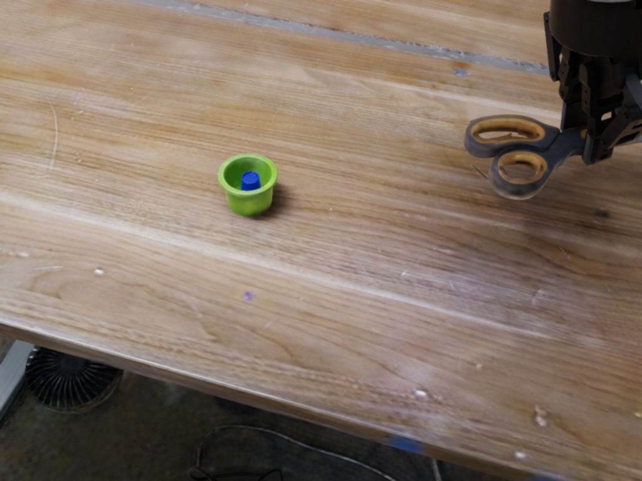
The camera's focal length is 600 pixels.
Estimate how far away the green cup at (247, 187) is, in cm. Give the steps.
Actual size ≈ 5.7 cm
Endpoints: (247, 153), (247, 216)
Size in pixels = 216 - 153 = 63 px
Depth = focal length × actual size / size in pixels = 600 × 5.7 / 63 = 54.3 cm
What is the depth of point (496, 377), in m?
0.449
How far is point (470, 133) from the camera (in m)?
0.513
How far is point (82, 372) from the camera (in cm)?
128.4
